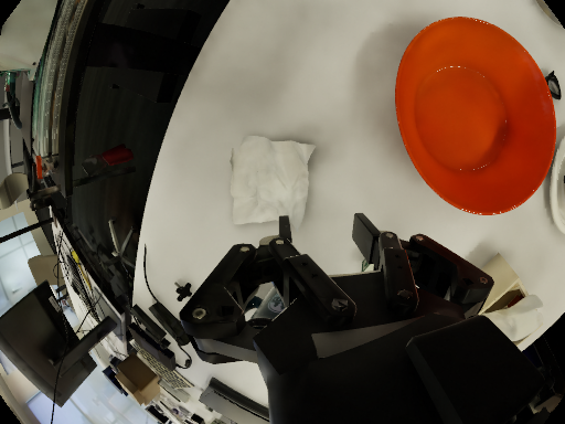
(1) Can you see whether the point at [466, 342] or the white crumpled tissue near [266, 199] is farther from the camera?
Solution: the white crumpled tissue near [266, 199]
(2) does the orange bowl near [462, 106] exceed 40 cm in distance from the camera
True or false?
Solution: false
(3) From the camera, how far is the black cable near [150, 347]?
Solution: approximately 57.7 cm
(4) Could you estimate how far the point at [454, 25] is from the camera?
Solution: approximately 11.2 cm
(5) From the white crumpled tissue near [266, 199], how far is the black cable near [150, 347]?
Solution: approximately 67.6 cm
(6) In this picture, how far from the camera is the point at [320, 62]?
Solution: approximately 21.8 cm
(7) Depth comparison between the point at [163, 221] and the point at [439, 184]: which is farther?
Solution: the point at [163, 221]
